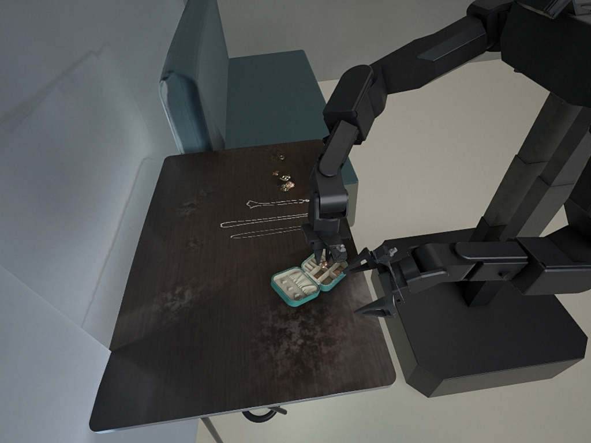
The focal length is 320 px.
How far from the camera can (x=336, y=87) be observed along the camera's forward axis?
0.757m

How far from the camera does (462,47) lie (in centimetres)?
71.2

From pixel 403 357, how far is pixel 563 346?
0.529 m

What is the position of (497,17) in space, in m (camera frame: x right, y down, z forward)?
(0.441, -0.446, 0.691)

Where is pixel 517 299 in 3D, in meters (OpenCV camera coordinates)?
(0.849, 0.298, 1.210)

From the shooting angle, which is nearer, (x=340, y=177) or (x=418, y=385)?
(x=340, y=177)

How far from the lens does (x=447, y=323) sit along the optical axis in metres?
1.165

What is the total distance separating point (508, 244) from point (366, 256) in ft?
0.947

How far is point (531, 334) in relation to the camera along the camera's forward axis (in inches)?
44.01

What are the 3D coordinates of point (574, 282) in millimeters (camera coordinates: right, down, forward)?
(567, 124, 645)

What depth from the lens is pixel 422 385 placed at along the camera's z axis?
115.2 centimetres

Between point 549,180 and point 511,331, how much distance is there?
0.626 m

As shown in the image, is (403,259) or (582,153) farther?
(582,153)

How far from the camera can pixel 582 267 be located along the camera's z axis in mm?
623

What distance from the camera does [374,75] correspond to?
755mm

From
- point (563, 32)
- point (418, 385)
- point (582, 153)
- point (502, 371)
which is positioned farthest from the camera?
point (418, 385)

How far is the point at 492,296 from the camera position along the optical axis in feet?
3.808

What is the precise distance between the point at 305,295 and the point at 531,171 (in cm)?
69.7

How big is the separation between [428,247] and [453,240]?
0.897m

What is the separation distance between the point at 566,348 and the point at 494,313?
226 millimetres

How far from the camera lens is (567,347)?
1.080 m

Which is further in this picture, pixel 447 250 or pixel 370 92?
pixel 370 92

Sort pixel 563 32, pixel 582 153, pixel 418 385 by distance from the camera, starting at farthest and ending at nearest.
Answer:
pixel 418 385 > pixel 582 153 > pixel 563 32
